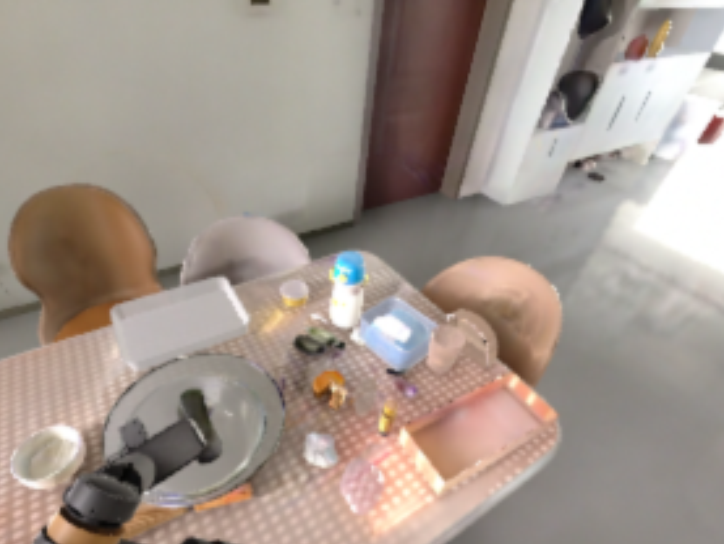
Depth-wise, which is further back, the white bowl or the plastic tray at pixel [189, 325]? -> The plastic tray is deeper.
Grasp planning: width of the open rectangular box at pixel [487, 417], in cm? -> Close to 14.6 centimetres.
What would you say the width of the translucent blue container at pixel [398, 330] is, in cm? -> About 18.2 centimetres, judging by the image.
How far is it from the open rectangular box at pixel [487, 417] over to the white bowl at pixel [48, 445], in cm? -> ~87.3 centimetres
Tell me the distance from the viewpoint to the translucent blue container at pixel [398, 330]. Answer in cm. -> 91.0 centimetres from the camera.
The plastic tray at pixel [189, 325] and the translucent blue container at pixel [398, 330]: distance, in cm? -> I get 52.7 centimetres.
